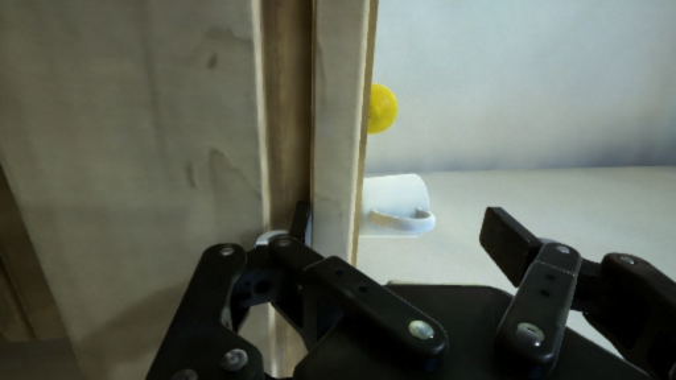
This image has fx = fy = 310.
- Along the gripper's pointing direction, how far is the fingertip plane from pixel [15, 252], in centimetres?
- 8.5cm
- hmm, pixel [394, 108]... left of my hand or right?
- Right
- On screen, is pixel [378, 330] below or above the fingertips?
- Below
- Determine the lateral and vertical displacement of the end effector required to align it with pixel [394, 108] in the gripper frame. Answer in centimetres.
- Right: 4.4cm; up: 1.7cm
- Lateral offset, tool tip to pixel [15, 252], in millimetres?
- Left: 319mm
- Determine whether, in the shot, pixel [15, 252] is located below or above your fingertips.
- Below
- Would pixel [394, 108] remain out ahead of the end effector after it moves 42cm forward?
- No
